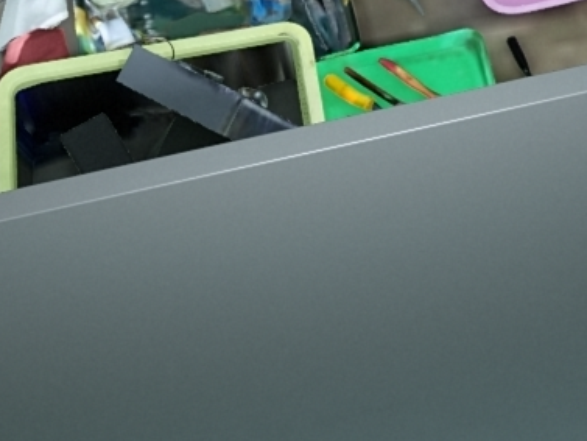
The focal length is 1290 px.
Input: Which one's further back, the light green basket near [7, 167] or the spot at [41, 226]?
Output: The light green basket near [7, 167].
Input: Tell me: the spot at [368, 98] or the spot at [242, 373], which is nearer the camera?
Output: The spot at [242, 373].
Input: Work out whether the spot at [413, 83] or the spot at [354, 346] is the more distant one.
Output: The spot at [413, 83].
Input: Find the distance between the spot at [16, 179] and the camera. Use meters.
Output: Approximately 1.53 meters.
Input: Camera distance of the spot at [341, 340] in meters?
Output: Approximately 1.04 meters.
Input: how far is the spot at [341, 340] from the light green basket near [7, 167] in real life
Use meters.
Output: Approximately 0.63 meters.
